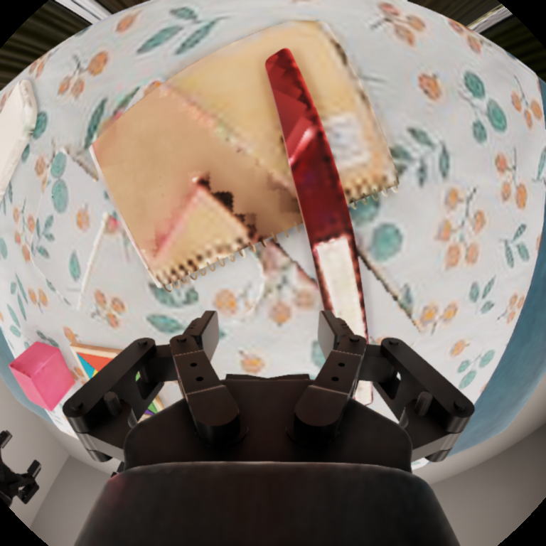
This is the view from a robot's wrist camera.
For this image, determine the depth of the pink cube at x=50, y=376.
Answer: The pink cube at x=50, y=376 is at a depth of 21.5 cm.
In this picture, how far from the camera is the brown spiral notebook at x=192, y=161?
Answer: The z-distance from the camera to the brown spiral notebook at x=192, y=161 is 15.5 cm.
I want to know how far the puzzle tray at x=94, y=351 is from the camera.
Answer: The estimated depth of the puzzle tray at x=94, y=351 from the camera is 22.6 cm.
